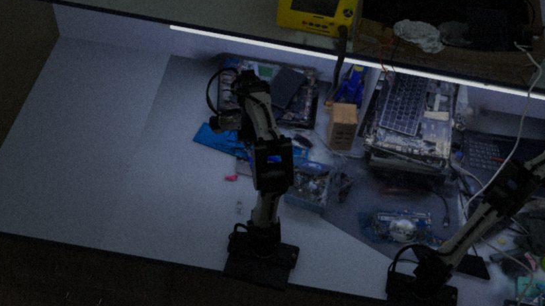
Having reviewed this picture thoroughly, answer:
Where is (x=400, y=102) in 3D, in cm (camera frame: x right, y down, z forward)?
(40.2, -15.8, 205.0)

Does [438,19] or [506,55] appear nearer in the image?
[506,55]

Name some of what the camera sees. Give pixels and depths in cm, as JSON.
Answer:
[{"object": "open laptop chassis", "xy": [267, 73], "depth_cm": 224.5}]

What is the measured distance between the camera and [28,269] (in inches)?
88.97

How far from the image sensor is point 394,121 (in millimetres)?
2015

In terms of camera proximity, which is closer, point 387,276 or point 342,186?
point 387,276

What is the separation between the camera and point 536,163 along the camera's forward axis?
5.380ft

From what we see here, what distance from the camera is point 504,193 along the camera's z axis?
1.65 metres

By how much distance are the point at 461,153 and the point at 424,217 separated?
278 mm

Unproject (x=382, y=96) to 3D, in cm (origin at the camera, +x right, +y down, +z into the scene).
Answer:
(34.8, -18.0, 206.8)

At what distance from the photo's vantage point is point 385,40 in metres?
1.72

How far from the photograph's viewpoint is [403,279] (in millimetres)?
1823

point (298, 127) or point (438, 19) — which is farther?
point (298, 127)

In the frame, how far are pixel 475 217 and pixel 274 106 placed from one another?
30.38 inches

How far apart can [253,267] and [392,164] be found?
55.0 cm

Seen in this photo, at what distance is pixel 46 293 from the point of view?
2402 mm

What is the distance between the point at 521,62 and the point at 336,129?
1.951ft

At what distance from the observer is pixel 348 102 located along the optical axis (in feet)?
7.12
